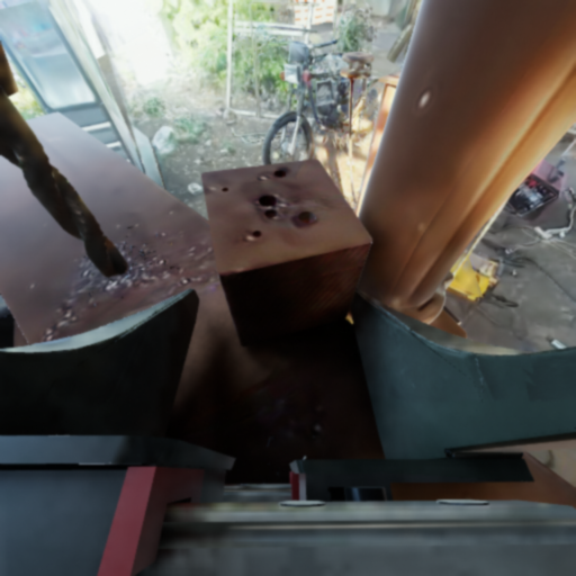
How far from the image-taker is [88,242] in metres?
0.071

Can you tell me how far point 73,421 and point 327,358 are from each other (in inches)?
4.21

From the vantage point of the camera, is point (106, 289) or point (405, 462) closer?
point (405, 462)

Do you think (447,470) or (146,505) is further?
(447,470)

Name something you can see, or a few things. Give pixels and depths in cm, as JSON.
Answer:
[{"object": "brown block", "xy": [288, 277], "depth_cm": 11.0}]

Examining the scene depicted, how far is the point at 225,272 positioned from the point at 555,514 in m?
0.092

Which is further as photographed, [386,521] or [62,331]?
[62,331]

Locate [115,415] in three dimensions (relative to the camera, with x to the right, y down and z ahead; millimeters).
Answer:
(-53, 39, 80)

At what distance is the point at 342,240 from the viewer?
0.362ft

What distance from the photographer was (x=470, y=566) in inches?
1.04

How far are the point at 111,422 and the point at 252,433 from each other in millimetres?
61

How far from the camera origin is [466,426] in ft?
0.206

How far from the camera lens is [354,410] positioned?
0.127m

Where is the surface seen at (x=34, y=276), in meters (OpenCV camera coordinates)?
(-0.163, -0.008, 0.170)

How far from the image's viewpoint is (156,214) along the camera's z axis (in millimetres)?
208

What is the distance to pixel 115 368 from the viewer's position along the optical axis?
0.079 meters

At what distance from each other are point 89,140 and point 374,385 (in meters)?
0.353

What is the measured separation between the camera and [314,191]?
0.427 feet
